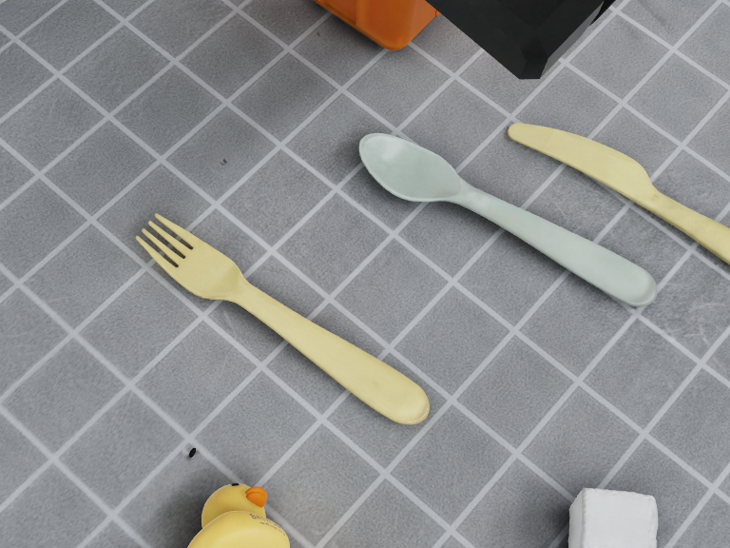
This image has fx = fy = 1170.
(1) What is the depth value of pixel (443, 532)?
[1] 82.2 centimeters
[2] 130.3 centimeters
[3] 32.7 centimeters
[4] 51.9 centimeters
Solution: [4] 51.9 centimeters
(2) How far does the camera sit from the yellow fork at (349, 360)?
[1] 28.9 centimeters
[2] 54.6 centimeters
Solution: [2] 54.6 centimeters
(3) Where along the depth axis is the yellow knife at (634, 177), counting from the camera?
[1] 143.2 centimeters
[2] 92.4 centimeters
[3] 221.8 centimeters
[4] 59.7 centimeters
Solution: [4] 59.7 centimeters
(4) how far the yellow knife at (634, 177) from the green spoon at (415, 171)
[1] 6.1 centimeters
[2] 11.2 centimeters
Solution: [2] 11.2 centimeters
